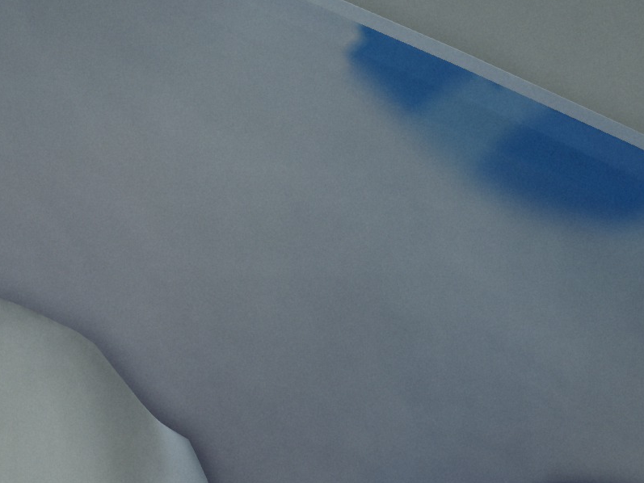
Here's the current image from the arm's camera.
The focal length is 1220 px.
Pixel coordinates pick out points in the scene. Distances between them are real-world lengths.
The spot at pixel x=103, y=461 lies at a distance from the spot at pixel x=69, y=81 of about 37mm.
In camera coordinates, the spot at pixel x=69, y=81 has a depth of 92mm.
From the lens, the spot at pixel x=495, y=172 is about 93mm away.
